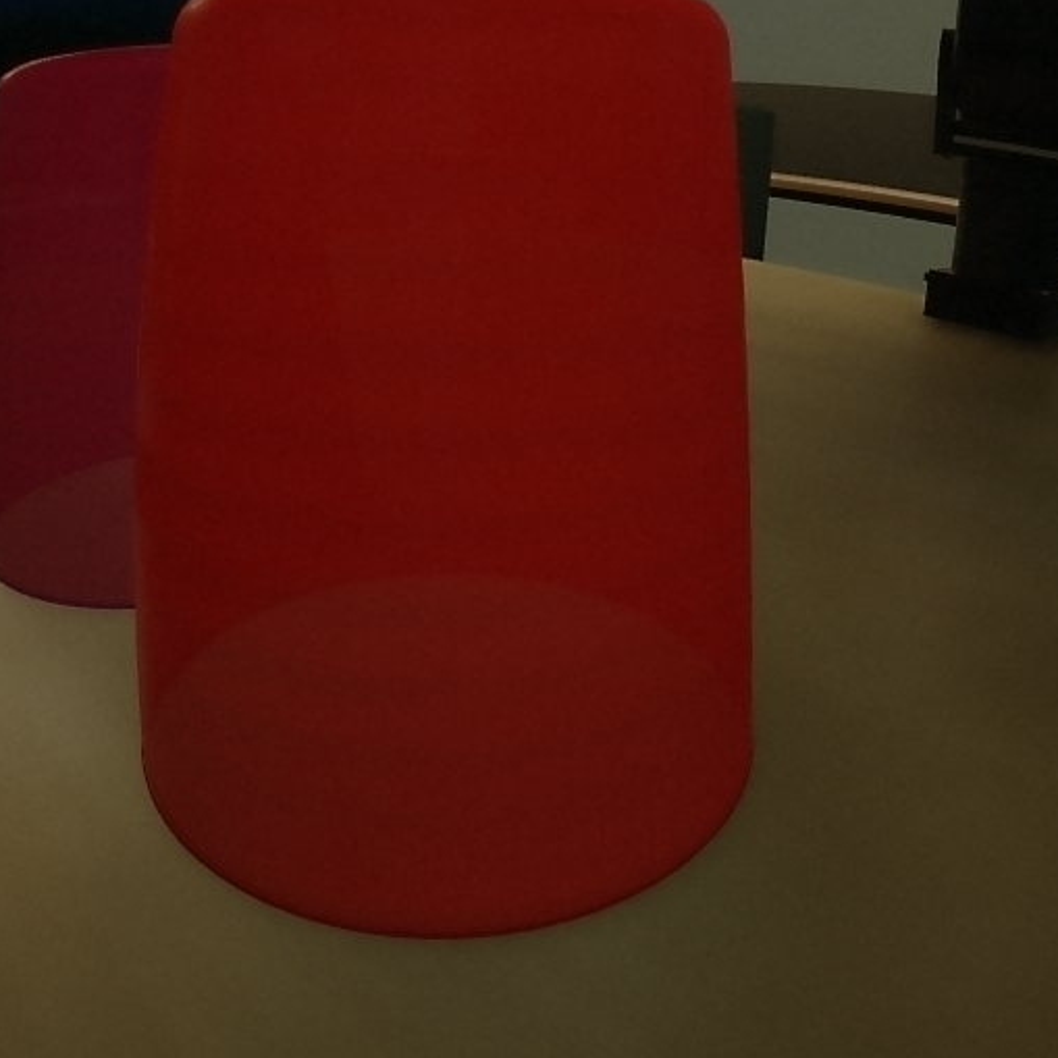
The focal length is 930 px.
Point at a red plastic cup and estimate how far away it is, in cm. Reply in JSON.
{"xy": [533, 666], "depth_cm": 7.3}
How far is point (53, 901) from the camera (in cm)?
7.6
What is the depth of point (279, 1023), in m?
0.068
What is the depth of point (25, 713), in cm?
10.3
